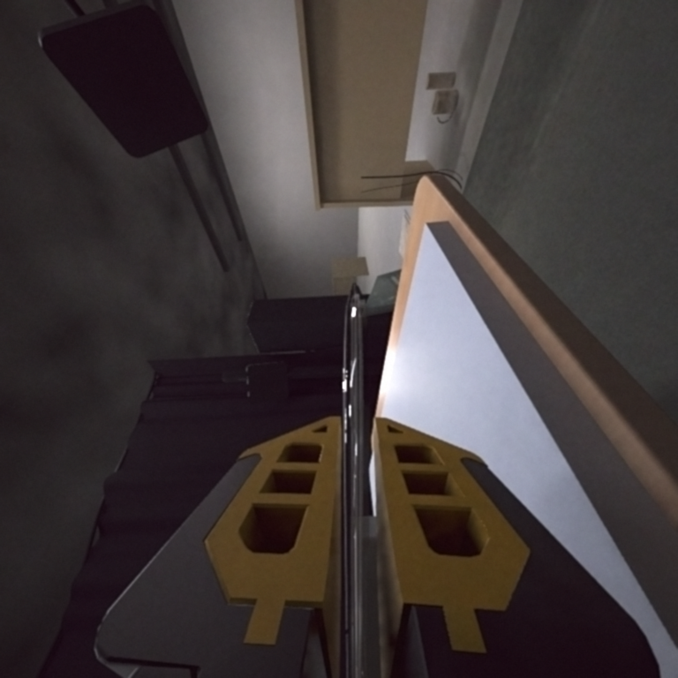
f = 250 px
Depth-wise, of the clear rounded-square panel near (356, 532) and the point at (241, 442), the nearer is the clear rounded-square panel near (356, 532).
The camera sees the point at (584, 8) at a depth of 62.6 cm.
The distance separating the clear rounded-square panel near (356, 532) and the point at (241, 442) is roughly 179.6 cm.
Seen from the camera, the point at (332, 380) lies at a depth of 190.4 cm.
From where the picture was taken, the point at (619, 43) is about 55.6 cm away.
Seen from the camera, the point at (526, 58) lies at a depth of 81.4 cm.
